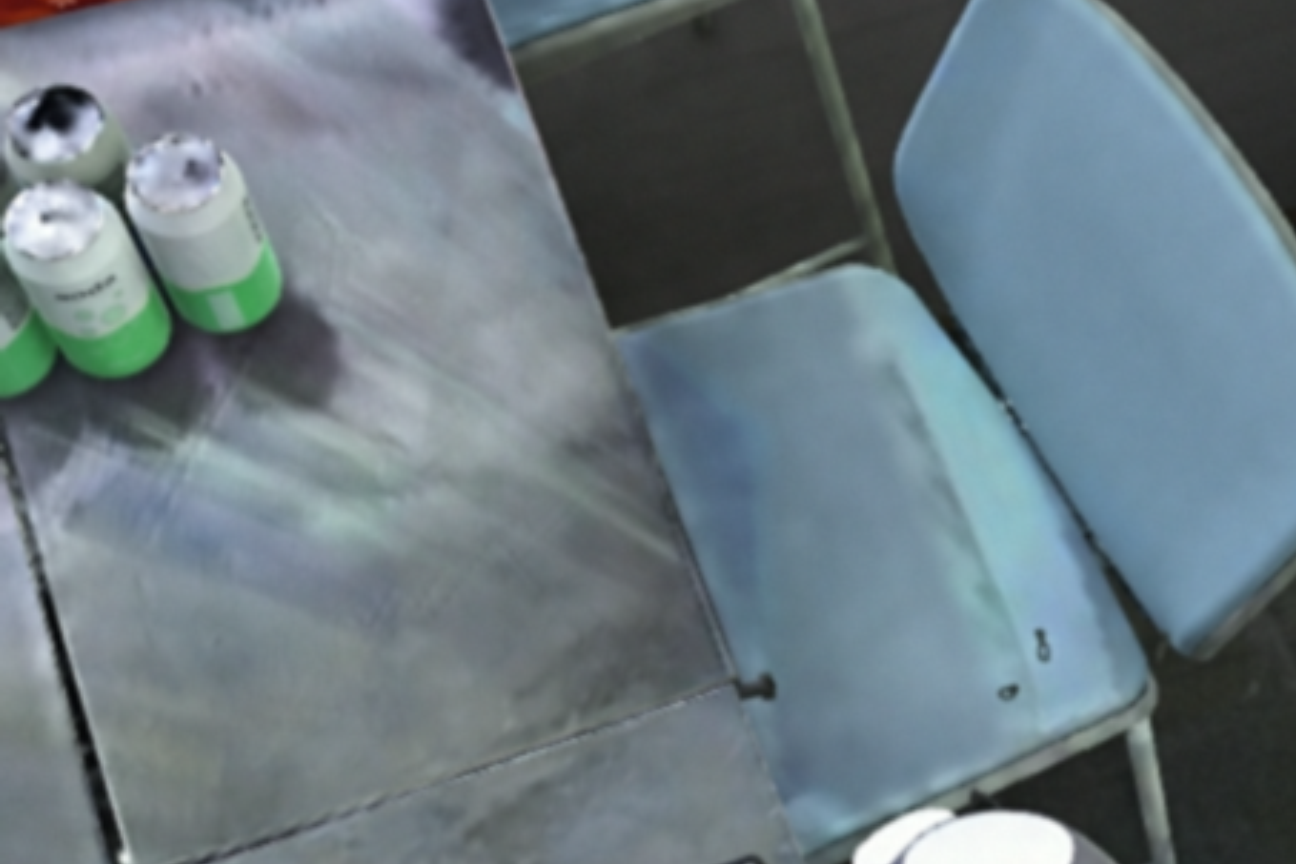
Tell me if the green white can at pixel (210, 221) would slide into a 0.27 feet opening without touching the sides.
Yes.
